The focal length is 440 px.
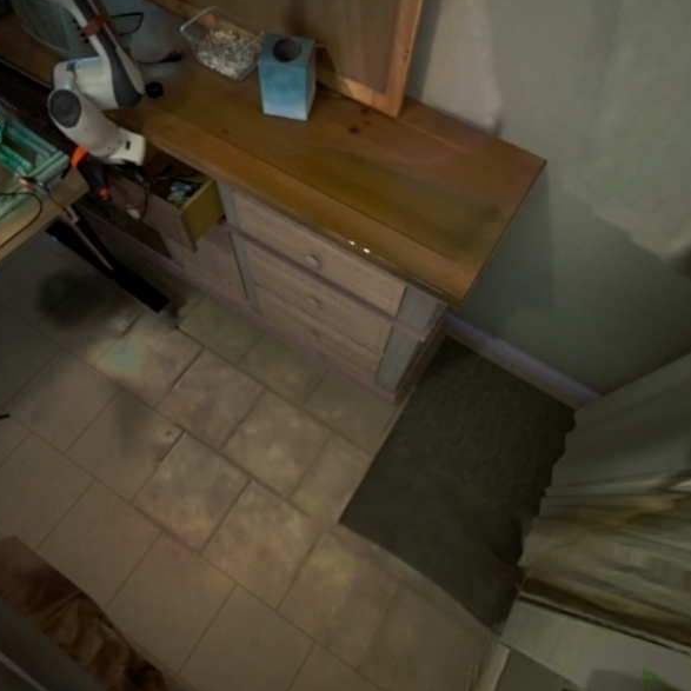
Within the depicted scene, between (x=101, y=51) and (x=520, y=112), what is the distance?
0.93 m

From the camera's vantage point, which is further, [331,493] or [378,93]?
[331,493]

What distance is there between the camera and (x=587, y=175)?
108.4cm

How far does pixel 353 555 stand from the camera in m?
1.53

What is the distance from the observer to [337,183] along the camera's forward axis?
1.04 m

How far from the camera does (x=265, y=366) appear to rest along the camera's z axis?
179.0cm

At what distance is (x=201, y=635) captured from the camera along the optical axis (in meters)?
1.41

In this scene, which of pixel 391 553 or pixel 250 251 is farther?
pixel 391 553

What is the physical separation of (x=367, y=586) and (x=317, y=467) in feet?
1.44

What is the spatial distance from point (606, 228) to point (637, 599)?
2.896 feet

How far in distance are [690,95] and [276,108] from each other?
87.6 cm

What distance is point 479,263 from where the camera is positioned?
0.96 metres

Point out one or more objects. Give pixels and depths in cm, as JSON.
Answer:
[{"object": "blue tissue box", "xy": [298, 65], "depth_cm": 100.5}, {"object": "wooden furniture", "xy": [268, 304], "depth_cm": 158.8}]

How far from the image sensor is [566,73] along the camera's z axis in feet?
3.08

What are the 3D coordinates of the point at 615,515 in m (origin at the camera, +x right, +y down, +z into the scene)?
(0.710, 0.448, 1.151)

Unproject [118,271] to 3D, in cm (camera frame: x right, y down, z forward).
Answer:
(-91.4, -29.6, 176.0)

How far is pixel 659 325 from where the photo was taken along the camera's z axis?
1.32 metres

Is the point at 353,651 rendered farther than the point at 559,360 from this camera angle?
No
